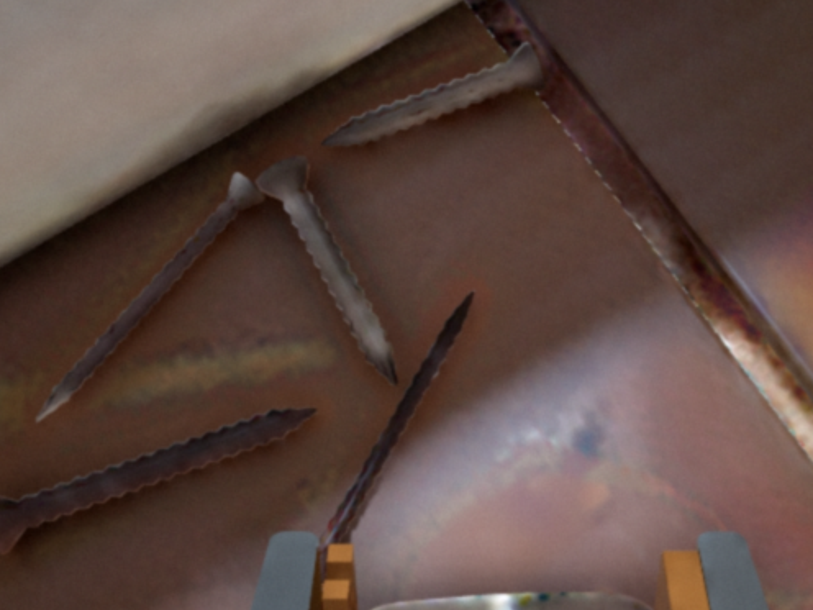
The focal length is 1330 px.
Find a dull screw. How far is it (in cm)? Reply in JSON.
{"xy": [500, 74], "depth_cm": 15.4}
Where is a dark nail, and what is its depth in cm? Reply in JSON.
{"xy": [407, 402], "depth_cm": 14.4}
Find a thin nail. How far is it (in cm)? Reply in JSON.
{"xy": [240, 194], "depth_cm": 15.0}
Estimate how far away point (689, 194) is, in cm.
15.4
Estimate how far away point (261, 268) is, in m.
0.151
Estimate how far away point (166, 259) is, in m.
0.152
